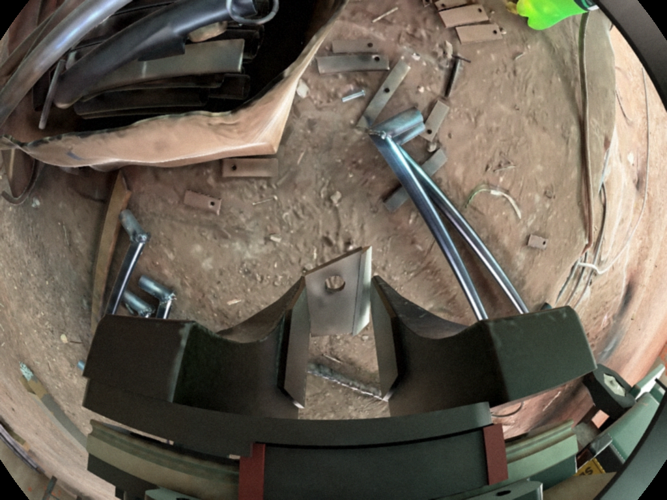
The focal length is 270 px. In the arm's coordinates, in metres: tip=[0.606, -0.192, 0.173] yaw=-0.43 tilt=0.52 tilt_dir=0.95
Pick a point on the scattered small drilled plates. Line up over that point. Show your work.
Scattered small drilled plates: pixel (372, 65)
Where the gripper would land: (320, 207)
Offset right in the picture ≈ 0.062 m
Offset up in the picture ≈ 0.160 m
Picture right, in the arm's axes = (cos(yaw), sin(yaw)) = (cos(-0.43), sin(-0.43)) = (0.909, -0.417)
Picture up, in the arm's axes = (-sin(yaw), cos(yaw)) = (0.417, 0.909)
Move = offset right × picture right + offset up × picture up = 0.062 × (0.909, -0.417) + 0.160 × (0.417, 0.909) = (0.123, 0.120) m
Goal = tip + move = (0.606, -0.192) + (0.123, 0.120) = (0.729, -0.072) m
Length of the move = √(0.123² + 0.120²) = 0.172 m
Already lined up (within 0.02 m)? 0.172 ≥ 0.02, so no
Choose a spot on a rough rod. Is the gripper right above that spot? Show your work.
Rough rod: pixel (354, 385)
Where the gripper would land: (320, 207)
Offset right in the picture ≈ 0.038 m
Offset up in the picture ≈ -0.283 m
Picture right, in the arm's axes = (cos(yaw), sin(yaw)) = (cos(-0.43), sin(-0.43)) = (0.909, -0.417)
Picture up, in the arm's axes = (-sin(yaw), cos(yaw)) = (0.417, 0.909)
Move = offset right × picture right + offset up × picture up = 0.038 × (0.909, -0.417) + (-0.283) × (0.417, 0.909) = (-0.083, -0.273) m
Goal = tip + move = (0.606, -0.192) + (-0.083, -0.273) = (0.523, -0.465) m
Length of the move = √((-0.083)² + (-0.273)²) = 0.285 m
Lined up (within 0.02 m)? 0.285 ≥ 0.02, so no
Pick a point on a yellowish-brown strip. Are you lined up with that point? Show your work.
Yellowish-brown strip: pixel (109, 233)
Where the gripper would land: (320, 207)
Offset right in the picture ≈ -0.294 m
Offset up in the picture ≈ -0.007 m
Picture right, in the arm's axes = (cos(yaw), sin(yaw)) = (cos(-0.43), sin(-0.43)) = (0.909, -0.417)
Picture up, in the arm's axes = (-sin(yaw), cos(yaw)) = (0.417, 0.909)
Move = offset right × picture right + offset up × picture up = -0.294 × (0.909, -0.417) + (-0.007) × (0.417, 0.909) = (-0.270, 0.116) m
Goal = tip + move = (0.606, -0.192) + (-0.270, 0.116) = (0.336, -0.076) m
Length of the move = √((-0.270)² + 0.116²) = 0.294 m
Lined up (within 0.02 m)? 0.294 ≥ 0.02, so no
